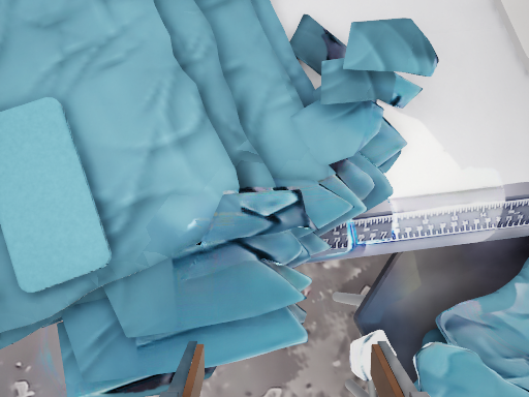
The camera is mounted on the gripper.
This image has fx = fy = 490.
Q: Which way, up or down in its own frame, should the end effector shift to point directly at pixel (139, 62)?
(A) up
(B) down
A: A
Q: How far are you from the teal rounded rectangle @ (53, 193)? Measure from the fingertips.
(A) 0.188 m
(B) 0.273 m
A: A
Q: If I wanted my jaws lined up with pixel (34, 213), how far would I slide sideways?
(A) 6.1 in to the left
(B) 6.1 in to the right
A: A
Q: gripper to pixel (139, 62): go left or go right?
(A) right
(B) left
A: B
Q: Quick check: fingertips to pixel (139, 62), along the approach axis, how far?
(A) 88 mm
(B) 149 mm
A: B
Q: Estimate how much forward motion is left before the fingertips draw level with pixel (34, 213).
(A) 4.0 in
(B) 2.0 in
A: A
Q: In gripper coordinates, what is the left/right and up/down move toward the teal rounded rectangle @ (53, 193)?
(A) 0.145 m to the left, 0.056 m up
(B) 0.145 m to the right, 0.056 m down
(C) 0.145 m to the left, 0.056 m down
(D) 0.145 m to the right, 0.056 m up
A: A
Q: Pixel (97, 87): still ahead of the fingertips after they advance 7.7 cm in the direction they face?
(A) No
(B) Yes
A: B
